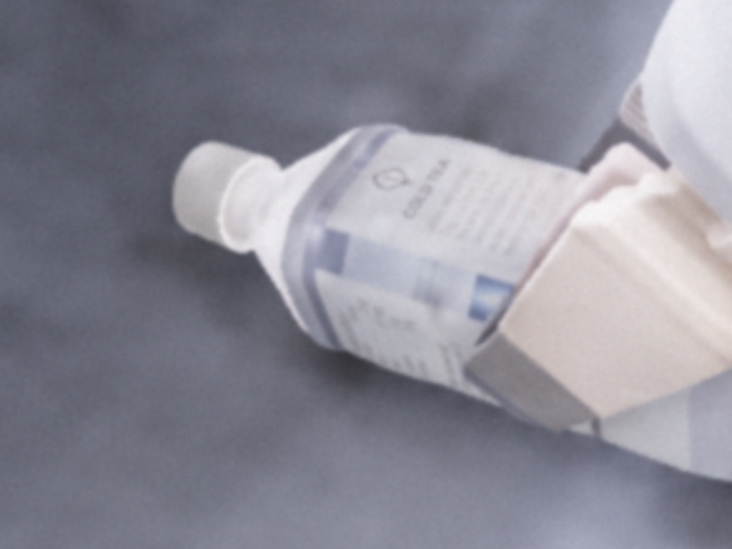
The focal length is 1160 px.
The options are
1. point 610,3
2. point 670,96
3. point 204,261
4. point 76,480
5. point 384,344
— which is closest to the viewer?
point 670,96

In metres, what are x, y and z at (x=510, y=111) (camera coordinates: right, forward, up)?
(0.056, 0.445, 0.063)

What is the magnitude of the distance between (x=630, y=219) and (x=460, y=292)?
0.268ft

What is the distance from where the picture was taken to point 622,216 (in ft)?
0.74

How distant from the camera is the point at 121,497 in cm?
35.9

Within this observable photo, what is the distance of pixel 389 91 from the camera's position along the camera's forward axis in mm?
467

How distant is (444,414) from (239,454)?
6.5cm

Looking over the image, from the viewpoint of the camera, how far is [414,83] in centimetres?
46.7

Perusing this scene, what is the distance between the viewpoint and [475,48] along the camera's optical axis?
0.47 meters

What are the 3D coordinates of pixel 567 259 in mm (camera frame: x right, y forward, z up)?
(42, 237, 3)

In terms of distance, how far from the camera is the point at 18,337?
0.41 meters

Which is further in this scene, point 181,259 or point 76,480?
point 181,259

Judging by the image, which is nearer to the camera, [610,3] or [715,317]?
[715,317]

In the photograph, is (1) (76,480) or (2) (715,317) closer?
(2) (715,317)

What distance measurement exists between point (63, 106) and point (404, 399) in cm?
22.7

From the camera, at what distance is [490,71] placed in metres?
0.46

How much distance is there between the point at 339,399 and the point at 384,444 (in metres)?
0.02

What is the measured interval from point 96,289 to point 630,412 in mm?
213

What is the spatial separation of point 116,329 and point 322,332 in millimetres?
97

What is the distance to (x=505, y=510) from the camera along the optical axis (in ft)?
1.08

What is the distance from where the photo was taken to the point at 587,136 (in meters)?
0.43

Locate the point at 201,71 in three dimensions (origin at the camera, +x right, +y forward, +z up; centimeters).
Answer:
(-7.0, 50.0, 8.7)

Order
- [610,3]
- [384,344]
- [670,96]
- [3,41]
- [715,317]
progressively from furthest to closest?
[3,41] → [610,3] → [384,344] → [715,317] → [670,96]
